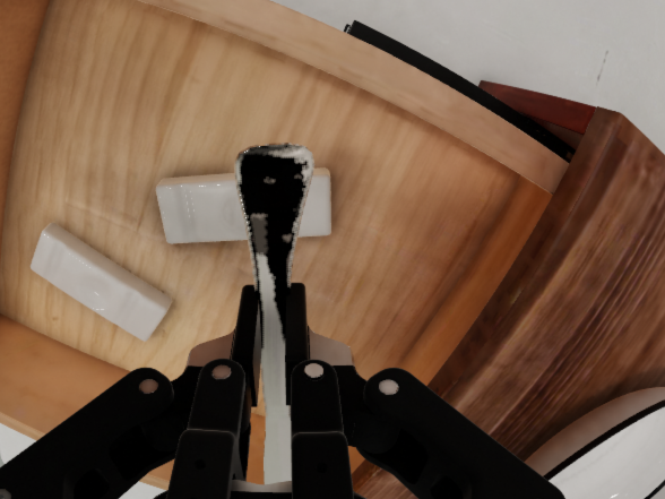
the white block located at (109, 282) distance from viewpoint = 10 in.
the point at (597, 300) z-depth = 7 in.
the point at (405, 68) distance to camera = 6 in.
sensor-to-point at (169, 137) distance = 9 in.
